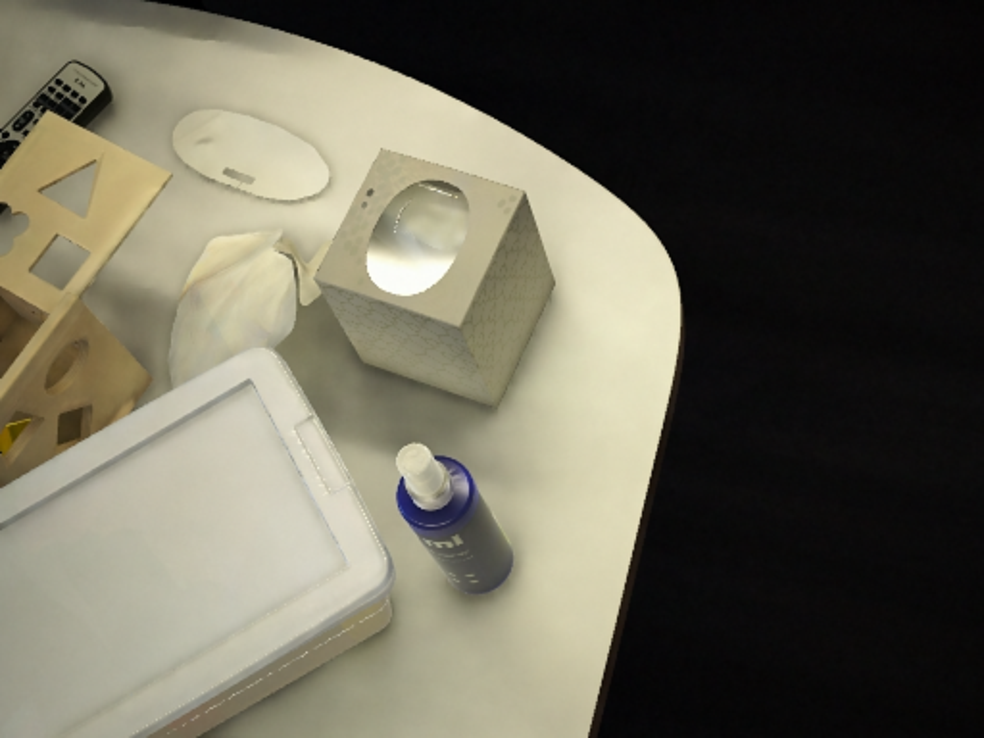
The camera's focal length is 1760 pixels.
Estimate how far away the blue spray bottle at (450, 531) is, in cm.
112.6
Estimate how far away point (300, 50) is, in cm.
144.6
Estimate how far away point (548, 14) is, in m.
2.34
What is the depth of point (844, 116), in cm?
218.2
